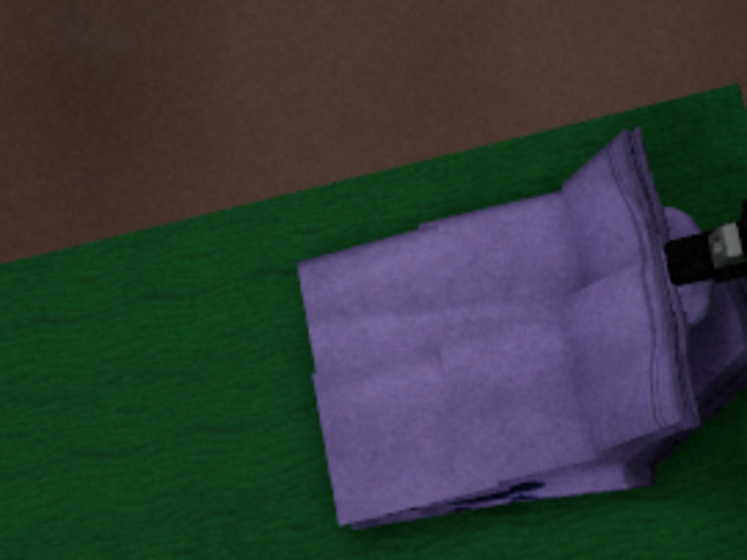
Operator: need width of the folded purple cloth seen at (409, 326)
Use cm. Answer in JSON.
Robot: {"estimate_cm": 21.1}
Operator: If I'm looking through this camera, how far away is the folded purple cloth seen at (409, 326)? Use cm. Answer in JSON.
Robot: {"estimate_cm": 70.8}
